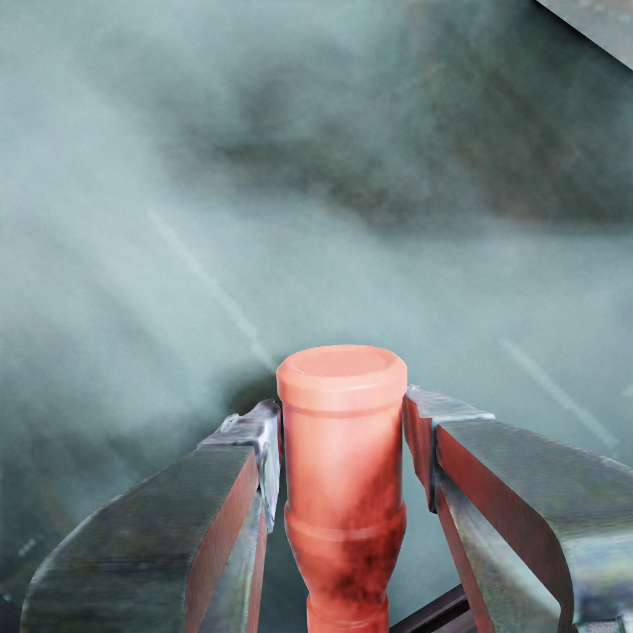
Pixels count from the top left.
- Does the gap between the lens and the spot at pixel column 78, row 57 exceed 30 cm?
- No.
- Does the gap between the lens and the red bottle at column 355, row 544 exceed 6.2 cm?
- Yes.
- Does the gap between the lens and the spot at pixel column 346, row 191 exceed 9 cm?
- Yes.
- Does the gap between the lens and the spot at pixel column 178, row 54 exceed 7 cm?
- Yes.
